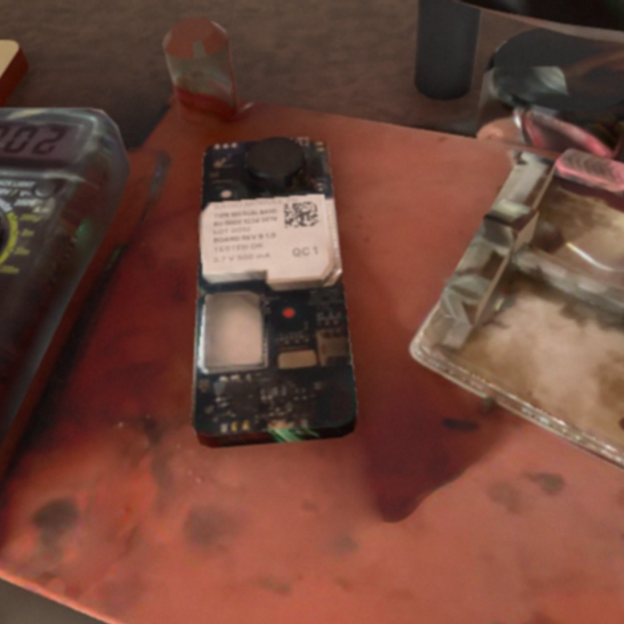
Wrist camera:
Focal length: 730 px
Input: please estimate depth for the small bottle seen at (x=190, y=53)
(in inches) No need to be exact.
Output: ~10 inches
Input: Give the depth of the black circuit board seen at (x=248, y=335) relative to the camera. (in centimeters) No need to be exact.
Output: ~21 centimeters
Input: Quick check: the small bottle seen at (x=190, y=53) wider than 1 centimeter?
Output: Yes
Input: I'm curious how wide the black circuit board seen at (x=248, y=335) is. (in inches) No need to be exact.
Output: ~2 inches
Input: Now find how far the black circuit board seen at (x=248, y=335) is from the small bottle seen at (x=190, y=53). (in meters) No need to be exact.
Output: ~0.11 meters
